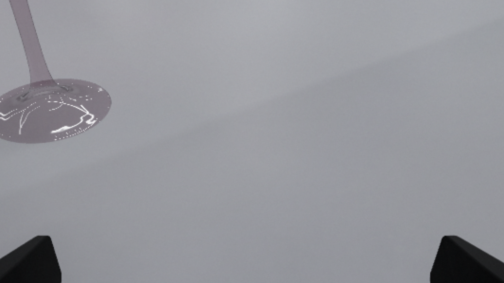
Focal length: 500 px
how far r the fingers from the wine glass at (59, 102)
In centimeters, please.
20.9
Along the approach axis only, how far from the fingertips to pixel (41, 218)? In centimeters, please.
8.8
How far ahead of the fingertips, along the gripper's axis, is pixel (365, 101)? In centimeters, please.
19.3
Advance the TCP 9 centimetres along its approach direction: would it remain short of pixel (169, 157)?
Yes.
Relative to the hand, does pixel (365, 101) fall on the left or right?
right
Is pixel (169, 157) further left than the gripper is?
Yes.
